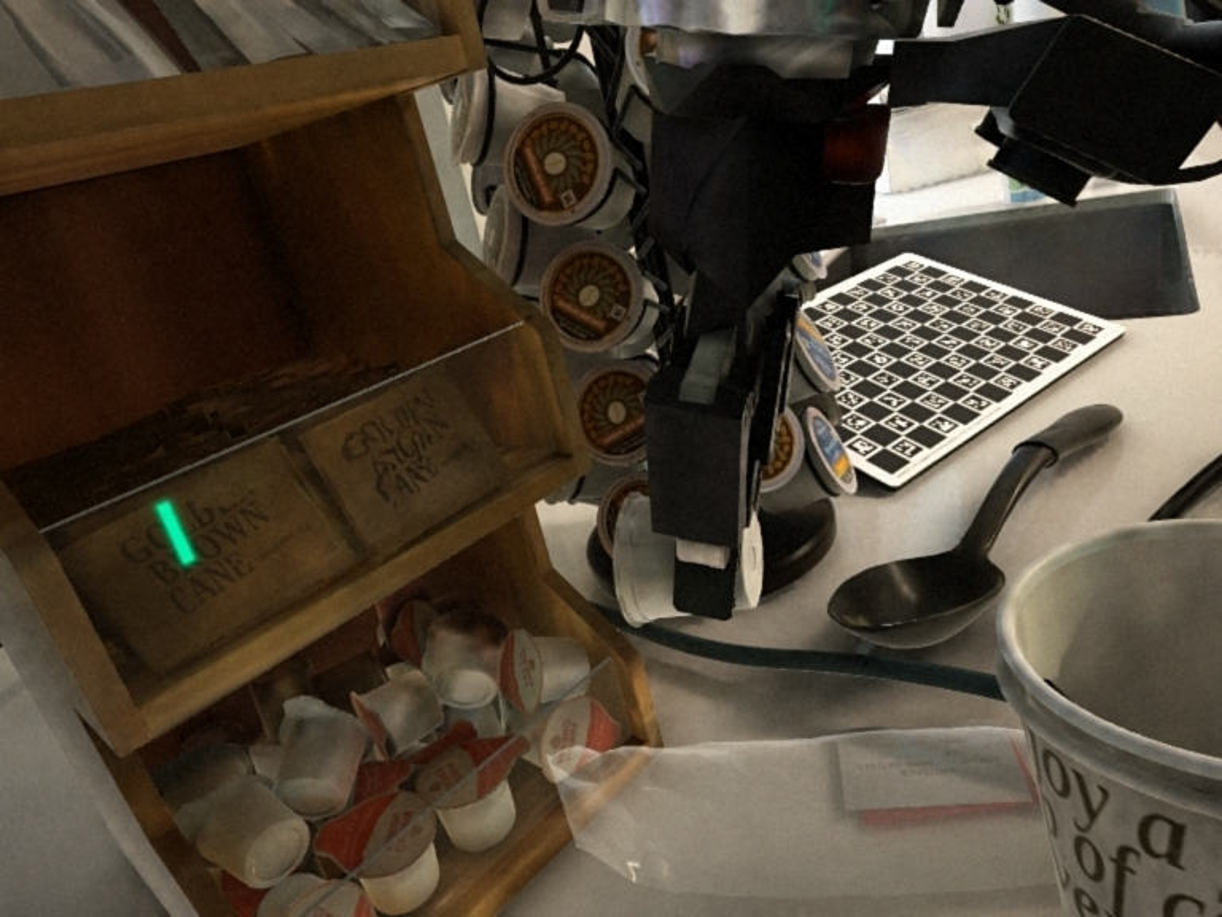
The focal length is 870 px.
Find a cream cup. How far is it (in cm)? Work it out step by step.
Pixel: (565, 663)
Endpoints: (537, 708), (550, 637)
Size in pixels = √((550 - 537)² + (708 - 637)²) = 72 px
True size ≈ 2.9 cm
Depth = focal length · true size / size in pixels = 870 · 2.9 / 72 = 35.0 cm
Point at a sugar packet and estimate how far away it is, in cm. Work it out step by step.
Pixel: (382, 511)
Endpoints: (397, 442), (443, 518)
Size in pixels = √((443 - 397)² + (518 - 442)²) = 89 px
True size ≈ 2.8 cm
Depth = focal length · true size / size in pixels = 870 · 2.8 / 89 = 27.4 cm
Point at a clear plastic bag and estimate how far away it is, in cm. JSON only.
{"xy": [942, 819], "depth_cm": 28.9}
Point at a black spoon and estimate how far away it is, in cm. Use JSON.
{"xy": [880, 610], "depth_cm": 39.7}
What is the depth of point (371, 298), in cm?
35.4
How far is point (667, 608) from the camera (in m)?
0.310
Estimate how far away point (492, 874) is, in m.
0.307
